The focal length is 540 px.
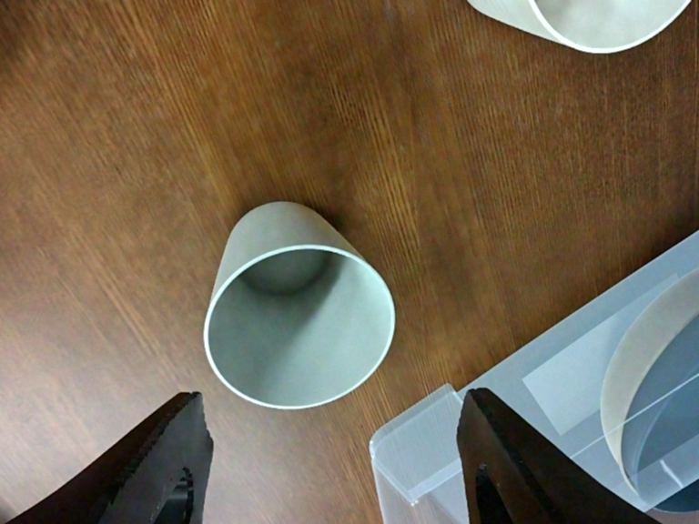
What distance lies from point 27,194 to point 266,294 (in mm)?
123

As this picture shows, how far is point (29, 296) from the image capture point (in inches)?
10.65

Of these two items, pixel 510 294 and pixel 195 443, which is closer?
pixel 195 443

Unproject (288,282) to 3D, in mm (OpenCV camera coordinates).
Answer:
(-34, 11, 296)

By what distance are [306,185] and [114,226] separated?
0.319ft

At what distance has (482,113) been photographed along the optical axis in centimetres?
28.2

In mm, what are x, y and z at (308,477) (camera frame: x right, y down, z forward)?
(-28, 146, 366)

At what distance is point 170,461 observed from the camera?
78 millimetres

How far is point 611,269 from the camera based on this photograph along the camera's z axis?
1.139ft

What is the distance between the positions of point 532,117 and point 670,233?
134 millimetres

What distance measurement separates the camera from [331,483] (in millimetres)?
373

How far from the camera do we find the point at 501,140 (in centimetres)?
29.1

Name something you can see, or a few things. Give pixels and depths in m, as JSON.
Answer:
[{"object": "light grey cup", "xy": [278, 283], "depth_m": 0.295}]

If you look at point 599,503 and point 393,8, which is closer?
point 599,503

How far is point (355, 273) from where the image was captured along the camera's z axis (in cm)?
25.9

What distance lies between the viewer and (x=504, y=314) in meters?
0.34

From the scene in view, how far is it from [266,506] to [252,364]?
17.6 centimetres

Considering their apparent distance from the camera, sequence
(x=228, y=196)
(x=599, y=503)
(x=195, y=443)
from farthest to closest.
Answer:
(x=228, y=196) → (x=195, y=443) → (x=599, y=503)
